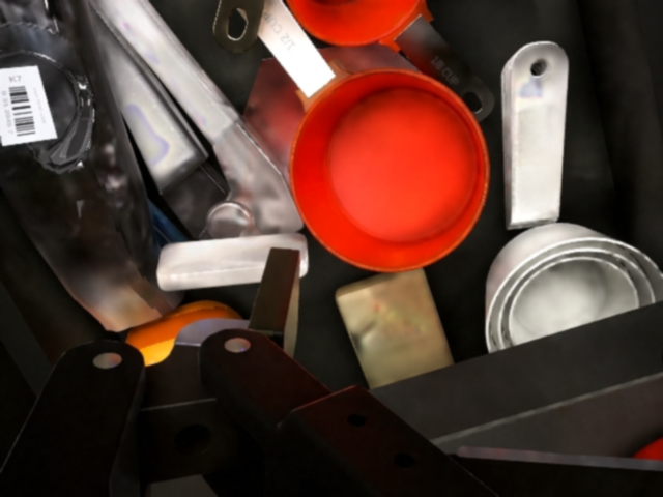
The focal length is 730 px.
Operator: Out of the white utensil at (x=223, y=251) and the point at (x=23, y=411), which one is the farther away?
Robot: the point at (x=23, y=411)
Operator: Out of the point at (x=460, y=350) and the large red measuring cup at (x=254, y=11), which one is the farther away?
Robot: the point at (x=460, y=350)
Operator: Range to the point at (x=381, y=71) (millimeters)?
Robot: 274 millimeters
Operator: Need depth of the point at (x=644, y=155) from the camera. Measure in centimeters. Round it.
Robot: 29 centimeters
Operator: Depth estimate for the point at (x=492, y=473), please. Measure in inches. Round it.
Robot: 4 inches
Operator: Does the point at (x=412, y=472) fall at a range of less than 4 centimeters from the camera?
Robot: no
